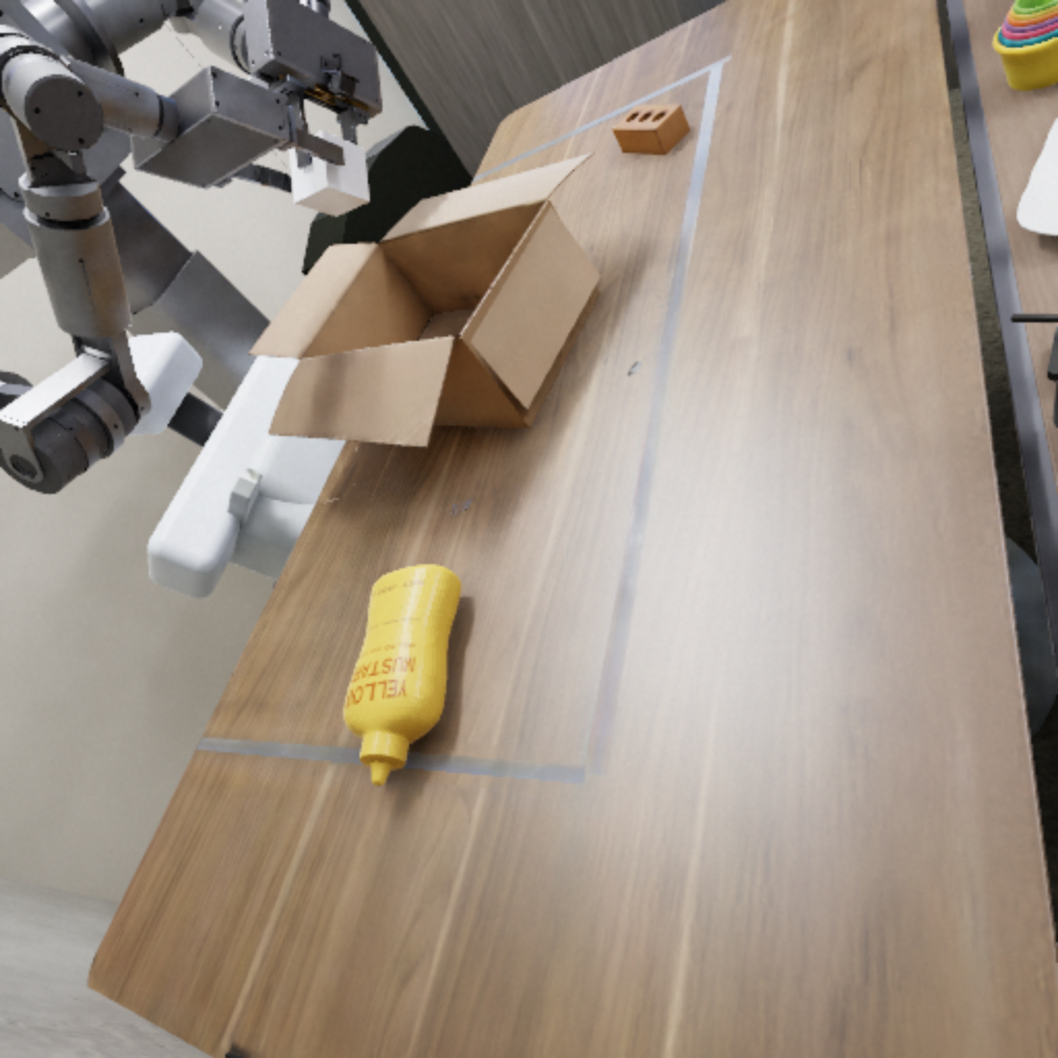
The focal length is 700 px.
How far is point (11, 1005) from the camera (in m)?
0.510
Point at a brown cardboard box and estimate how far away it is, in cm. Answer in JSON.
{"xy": [459, 298], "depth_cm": 97.6}
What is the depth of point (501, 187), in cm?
86.1
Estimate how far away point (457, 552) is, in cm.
71.1
